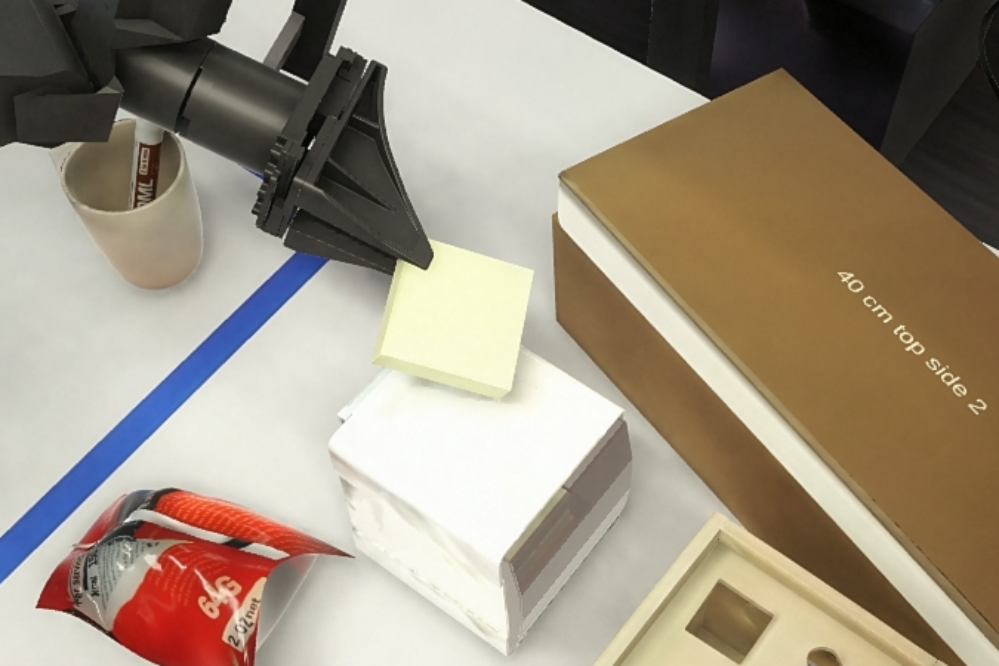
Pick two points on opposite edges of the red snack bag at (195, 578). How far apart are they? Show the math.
Actual span ≈ 9.9 cm
Endpoints: (155, 664), (232, 501)
Span in the image = √((232 − 155)² + (664 − 501)²) = 180 px
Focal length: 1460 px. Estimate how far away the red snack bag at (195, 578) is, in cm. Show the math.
Depth = focal length × actual span / span in the image = 1460 × 9.9 / 180 = 80.3 cm
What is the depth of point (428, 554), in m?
0.82
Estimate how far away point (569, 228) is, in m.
0.89
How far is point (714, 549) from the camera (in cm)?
76.5
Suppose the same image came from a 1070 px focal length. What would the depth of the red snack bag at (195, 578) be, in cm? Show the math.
Depth = focal length × actual span / span in the image = 1070 × 9.9 / 180 = 58.9 cm
